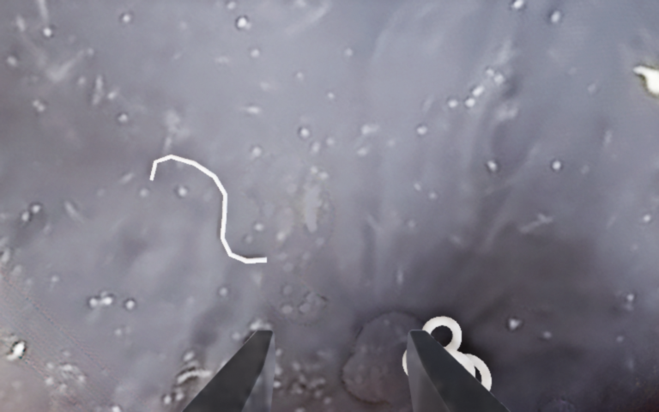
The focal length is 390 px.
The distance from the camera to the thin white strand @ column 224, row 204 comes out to 15 cm.
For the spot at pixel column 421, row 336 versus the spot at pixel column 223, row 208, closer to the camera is the spot at pixel column 421, row 336.
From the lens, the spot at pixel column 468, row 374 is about 8 cm away.
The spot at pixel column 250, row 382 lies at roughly 7 cm from the camera.
